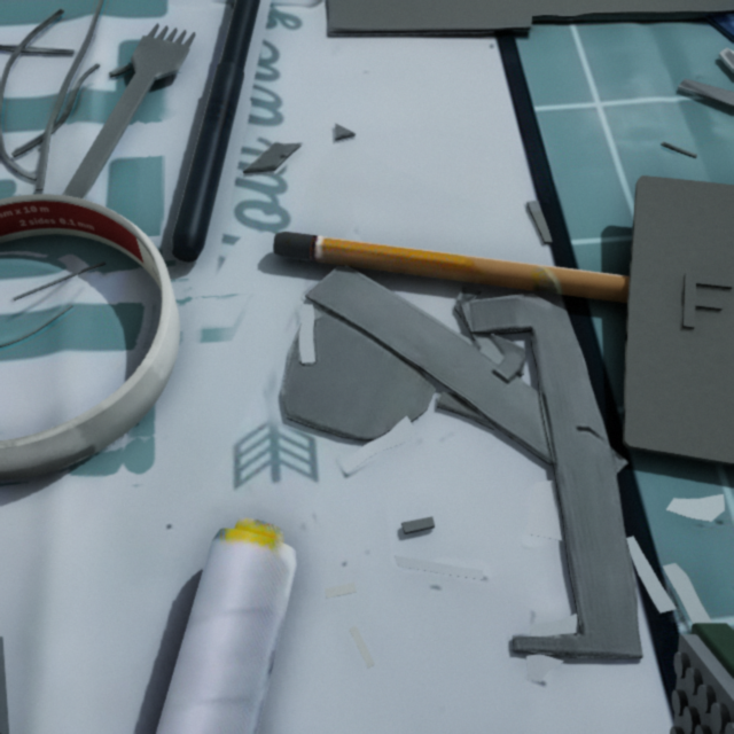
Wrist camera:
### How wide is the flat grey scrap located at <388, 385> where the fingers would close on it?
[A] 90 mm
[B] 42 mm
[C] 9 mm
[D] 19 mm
[B]

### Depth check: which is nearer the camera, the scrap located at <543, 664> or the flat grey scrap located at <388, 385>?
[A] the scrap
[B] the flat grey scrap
[A]

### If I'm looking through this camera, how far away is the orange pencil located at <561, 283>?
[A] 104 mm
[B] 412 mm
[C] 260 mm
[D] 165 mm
[C]

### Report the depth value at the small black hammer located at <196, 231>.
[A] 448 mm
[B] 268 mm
[B]

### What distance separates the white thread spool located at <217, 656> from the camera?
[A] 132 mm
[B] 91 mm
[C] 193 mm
[C]

